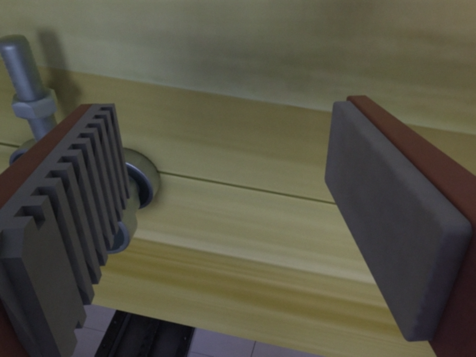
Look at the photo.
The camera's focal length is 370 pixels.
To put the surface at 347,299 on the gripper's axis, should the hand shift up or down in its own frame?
down

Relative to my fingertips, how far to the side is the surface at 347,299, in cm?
right 7.8

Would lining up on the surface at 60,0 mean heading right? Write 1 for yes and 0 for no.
0

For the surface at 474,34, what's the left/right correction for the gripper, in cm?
right 8.9

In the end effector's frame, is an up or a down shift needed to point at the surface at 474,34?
up

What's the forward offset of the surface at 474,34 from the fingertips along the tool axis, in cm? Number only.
6.4

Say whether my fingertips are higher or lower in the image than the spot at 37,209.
higher

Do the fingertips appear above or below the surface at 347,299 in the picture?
above

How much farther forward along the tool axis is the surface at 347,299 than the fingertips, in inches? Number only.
3.7

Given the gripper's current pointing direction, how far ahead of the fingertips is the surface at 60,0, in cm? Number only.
9.8

